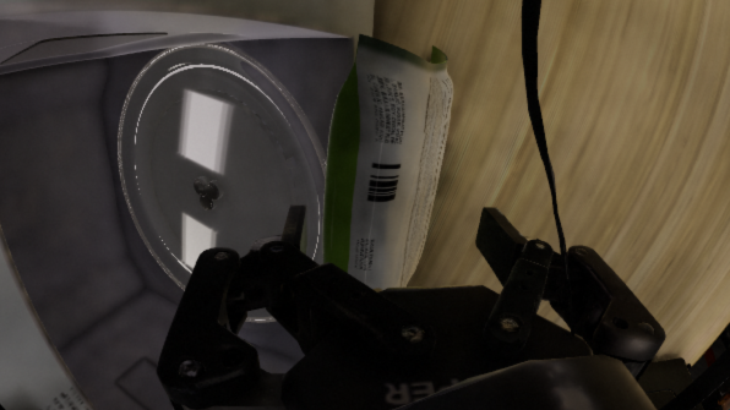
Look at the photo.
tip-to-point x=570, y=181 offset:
13.2 centimetres right, 0.8 centimetres up, 2.8 centimetres forward.
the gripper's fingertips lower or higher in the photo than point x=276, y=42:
Lower.
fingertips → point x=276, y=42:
12.7 centimetres.
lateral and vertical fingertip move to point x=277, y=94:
6.6 centimetres left, 5.4 centimetres up.
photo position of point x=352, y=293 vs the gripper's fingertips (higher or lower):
Lower.
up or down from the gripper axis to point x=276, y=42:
Up.
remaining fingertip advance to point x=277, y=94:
6.6 centimetres.
